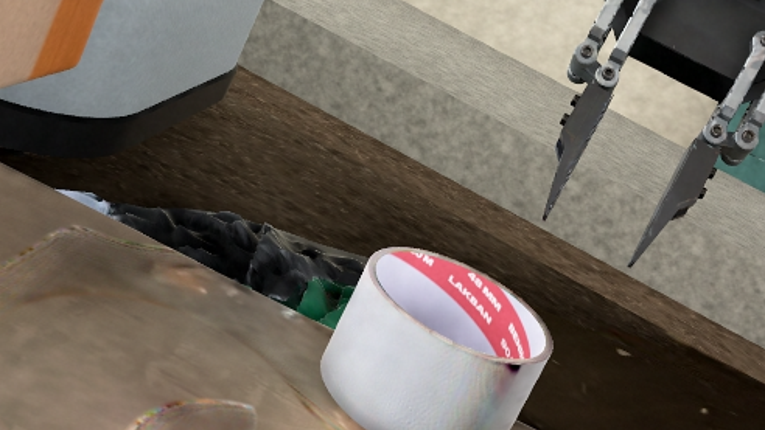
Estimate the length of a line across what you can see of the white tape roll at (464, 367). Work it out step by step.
True size ≈ 7.7 cm
Opposite edges: (343, 312), (525, 403)
Size in pixels = √((525 - 343)² + (403 - 312)²) = 203 px
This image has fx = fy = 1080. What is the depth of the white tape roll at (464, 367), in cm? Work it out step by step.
Distance from the camera = focal length · true size / size in pixels = 1080 · 7.7 / 203 = 41.0 cm
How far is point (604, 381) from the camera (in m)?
1.336
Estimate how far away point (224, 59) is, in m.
1.403
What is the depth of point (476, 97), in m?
1.896
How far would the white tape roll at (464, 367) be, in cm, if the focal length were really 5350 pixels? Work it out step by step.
Distance from the camera = focal length · true size / size in pixels = 5350 · 7.7 / 203 = 202.9 cm
